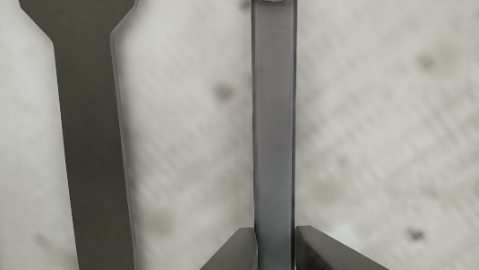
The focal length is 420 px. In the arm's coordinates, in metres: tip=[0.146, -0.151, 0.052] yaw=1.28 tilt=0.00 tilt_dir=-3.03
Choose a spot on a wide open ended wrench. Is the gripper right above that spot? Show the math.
Wide open ended wrench: at (98, 100)
Going straight down, the gripper lands at: (263, 209)
Offset right in the picture ≈ -0.047 m
Offset up in the picture ≈ 0.037 m
Picture right, in the arm's axes = (cos(yaw), sin(yaw)) = (cos(1.28), sin(1.28)) = (0.287, 0.958)
Picture up, in the arm's axes = (-sin(yaw), cos(yaw)) = (-0.958, 0.287)
Move = offset right × picture right + offset up × picture up = -0.047 × (0.287, 0.958) + 0.037 × (-0.958, 0.287) = (-0.049, -0.034) m
Goal = tip + move = (0.146, -0.151) + (-0.049, -0.034) = (0.097, -0.185) m
Length of the move = √((-0.049)² + (-0.034)²) = 0.060 m
Lined up (within 0.02 m)? 0.060 ≥ 0.02, so no
